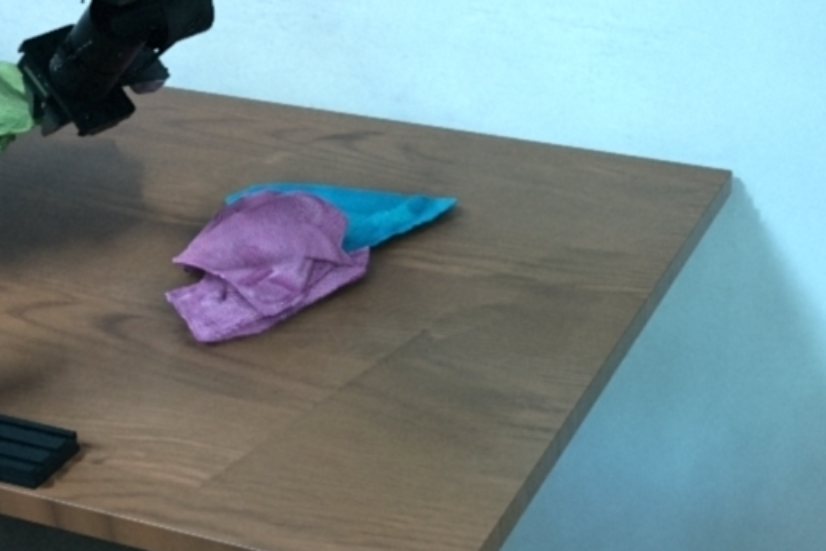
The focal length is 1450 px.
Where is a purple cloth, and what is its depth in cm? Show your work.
Location: (301, 245)
Edge pixels: (178, 312), (347, 218)
Apparent size = √((347 − 178)² + (312 − 218)²) = 193 px
True size ≈ 19.6 cm
Depth = focal length × true size ÷ apparent size = 1450 × 19.6 ÷ 193 = 147.3 cm
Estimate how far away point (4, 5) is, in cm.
195.9
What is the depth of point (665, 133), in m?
1.723
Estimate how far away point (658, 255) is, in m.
1.528
